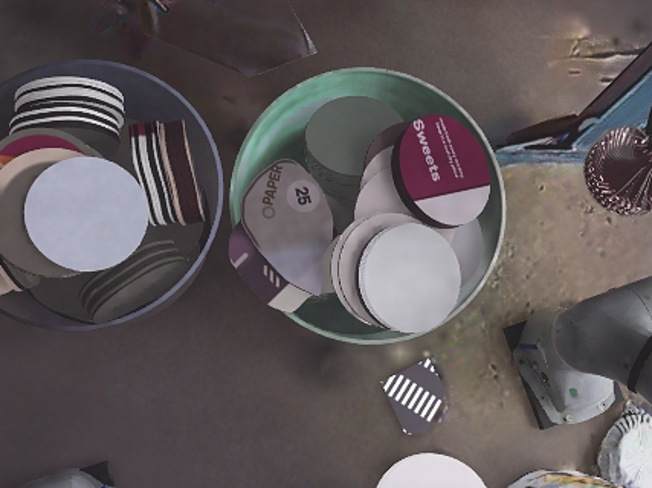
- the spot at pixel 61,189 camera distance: 1.19m.
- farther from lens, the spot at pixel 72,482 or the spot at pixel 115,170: The spot at pixel 115,170.
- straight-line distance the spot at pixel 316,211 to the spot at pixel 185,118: 0.29m.
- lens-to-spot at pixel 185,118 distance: 1.38m.
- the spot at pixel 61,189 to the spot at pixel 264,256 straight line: 0.33m.
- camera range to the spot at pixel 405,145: 1.29m.
